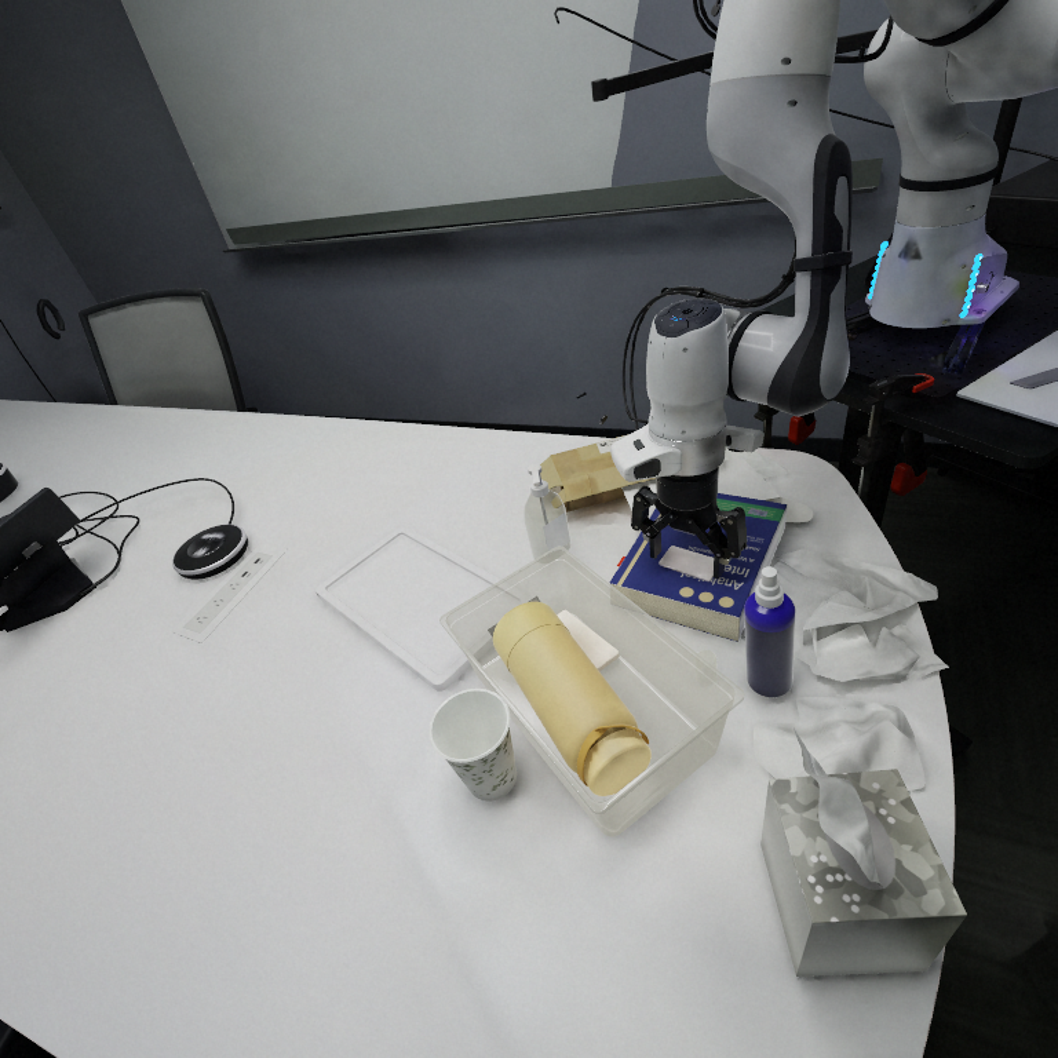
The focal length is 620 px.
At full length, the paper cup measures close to 12 centimeters.
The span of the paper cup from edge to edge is 8 centimeters.
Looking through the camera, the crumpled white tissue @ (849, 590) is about 82 centimeters away.
